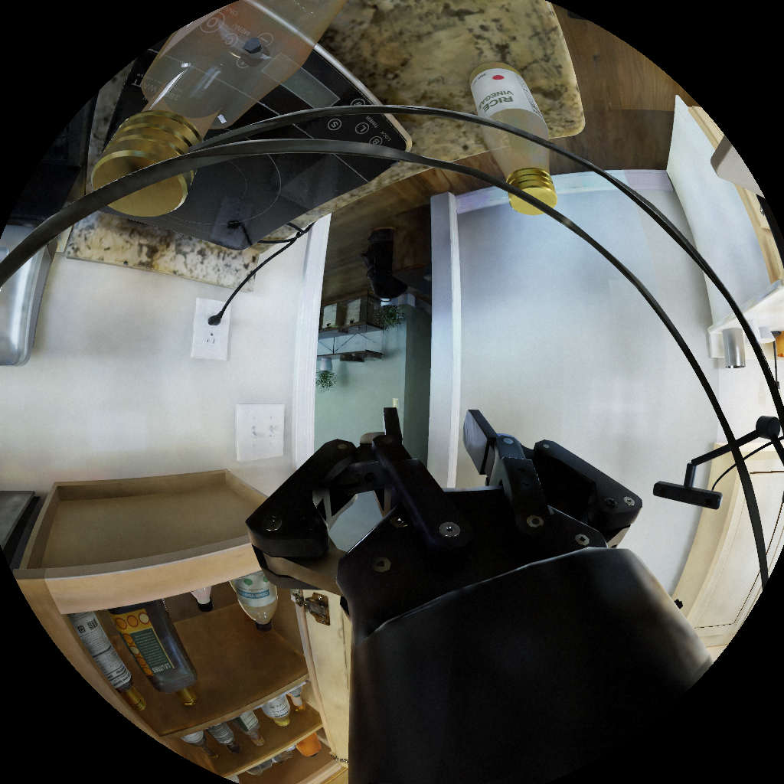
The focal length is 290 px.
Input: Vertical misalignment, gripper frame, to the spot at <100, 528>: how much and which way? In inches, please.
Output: Around 6.7 in down, I think.
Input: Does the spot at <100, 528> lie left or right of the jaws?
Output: Hmm, left.
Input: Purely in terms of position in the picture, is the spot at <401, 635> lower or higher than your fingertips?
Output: In the picture, the spot at <401, 635> appears lower than the fingertips.
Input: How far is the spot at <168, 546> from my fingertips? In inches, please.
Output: 13.7 in away.
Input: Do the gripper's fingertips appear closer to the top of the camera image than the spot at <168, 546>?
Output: Yes.
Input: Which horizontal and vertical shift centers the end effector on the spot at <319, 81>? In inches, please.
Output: You'd go 3.2 in left and 10.9 in up.
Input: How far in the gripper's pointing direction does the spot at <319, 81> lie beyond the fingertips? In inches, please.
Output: 2.6 in from the fingertips.
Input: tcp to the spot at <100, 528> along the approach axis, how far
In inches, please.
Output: 0.2 in.
